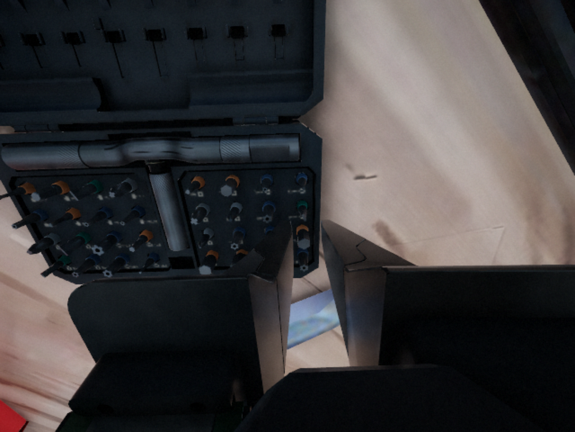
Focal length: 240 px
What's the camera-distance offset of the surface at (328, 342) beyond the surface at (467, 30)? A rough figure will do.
The gap is 9 centimetres.
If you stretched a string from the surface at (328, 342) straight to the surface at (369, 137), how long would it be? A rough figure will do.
Looks like 16 centimetres.
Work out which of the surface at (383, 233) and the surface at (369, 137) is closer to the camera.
Closer: the surface at (369, 137)
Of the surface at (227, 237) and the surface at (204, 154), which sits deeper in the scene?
The surface at (227, 237) is further.
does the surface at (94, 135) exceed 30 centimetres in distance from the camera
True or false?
false
